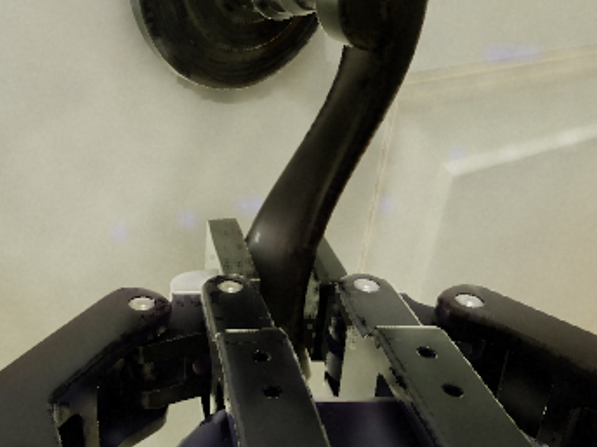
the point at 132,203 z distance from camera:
7in.
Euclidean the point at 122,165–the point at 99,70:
1in.
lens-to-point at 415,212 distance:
11in.
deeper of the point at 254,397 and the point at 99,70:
The point at 99,70.
